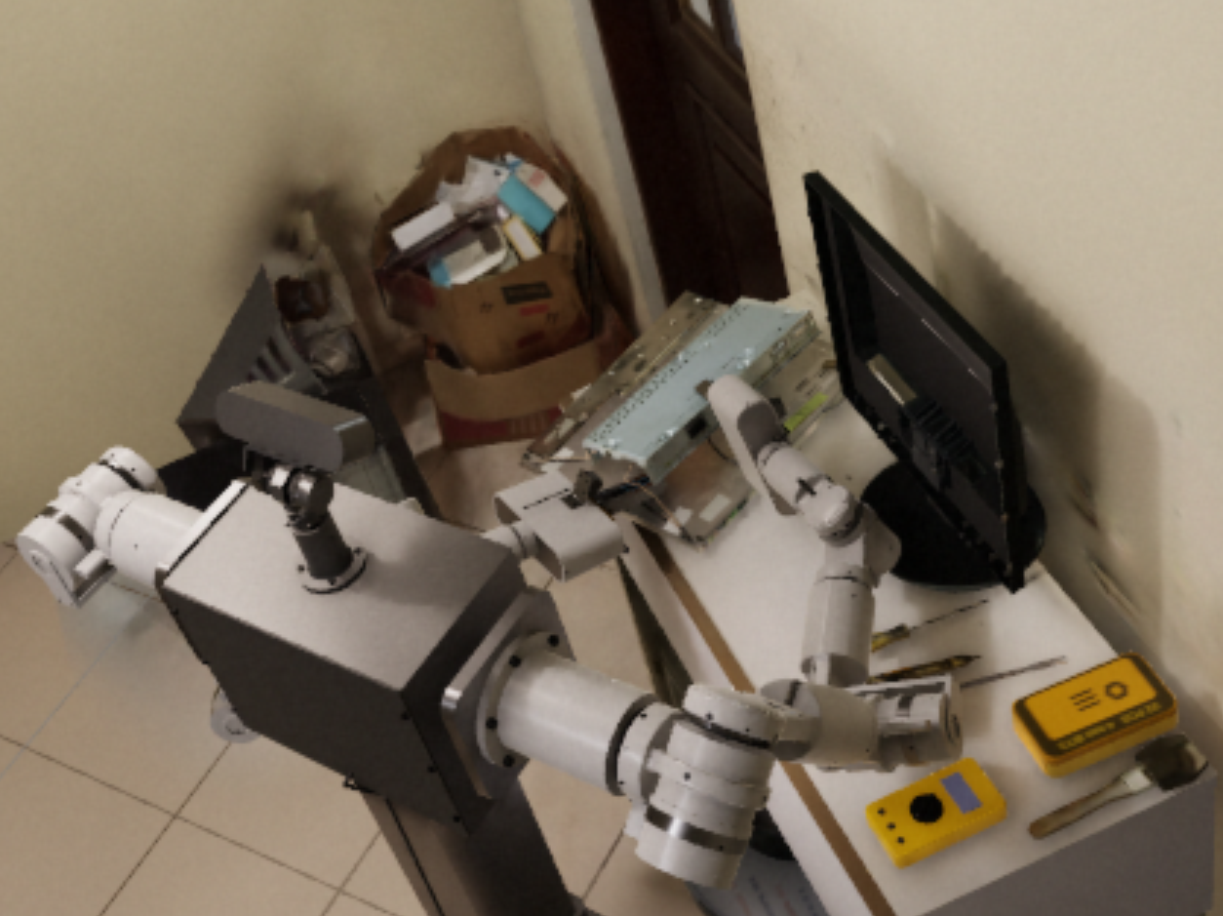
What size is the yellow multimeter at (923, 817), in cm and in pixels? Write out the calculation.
True span ≈ 13.0 cm
Edges: (879, 839), (993, 784)
Span in the image = √((993 - 879)² + (839 - 784)²) = 127 px
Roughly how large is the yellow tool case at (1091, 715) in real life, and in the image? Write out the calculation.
True span ≈ 15.2 cm
Edges: (1024, 744), (1164, 684)
Span in the image = √((1164 - 1024)² + (744 - 684)²) = 152 px
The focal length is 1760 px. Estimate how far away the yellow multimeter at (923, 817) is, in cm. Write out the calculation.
Distance = focal length · true span / span in the image = 1760 · 13.0 / 127 = 180.2 cm
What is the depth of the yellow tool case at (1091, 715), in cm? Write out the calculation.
Distance = focal length · true span / span in the image = 1760 · 15.2 / 152 = 176.0 cm
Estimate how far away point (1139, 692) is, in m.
1.790
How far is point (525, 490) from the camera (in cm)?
215.7
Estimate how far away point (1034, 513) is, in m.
2.018
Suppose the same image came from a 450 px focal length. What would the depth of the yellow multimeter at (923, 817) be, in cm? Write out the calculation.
Distance = focal length · true span / span in the image = 450 · 13.0 / 127 = 46.1 cm
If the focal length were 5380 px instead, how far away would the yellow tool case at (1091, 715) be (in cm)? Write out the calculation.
Distance = focal length · true span / span in the image = 5380 · 15.2 / 152 = 538.0 cm
